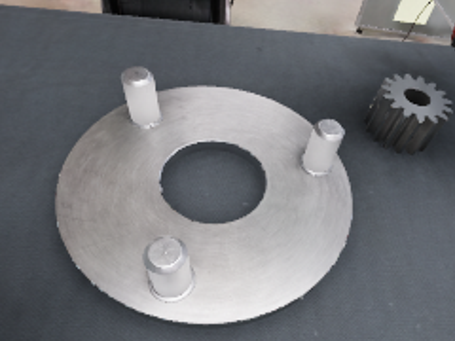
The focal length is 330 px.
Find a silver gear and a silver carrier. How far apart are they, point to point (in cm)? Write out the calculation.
Silver gear: at (408, 105), depth ≈ 18.2 cm
Silver carrier: at (302, 160), depth ≈ 17.2 cm
Gap across the image ≈ 6.8 cm
Depth gap = 18.2 - 17.2 = 1.0 cm
Distance = √(gap across the image² + depth gap²) = √(6.8² + 1.0²) = 6.9 cm
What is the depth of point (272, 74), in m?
0.22
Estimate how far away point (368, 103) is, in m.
0.22
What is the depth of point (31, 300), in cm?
12.6
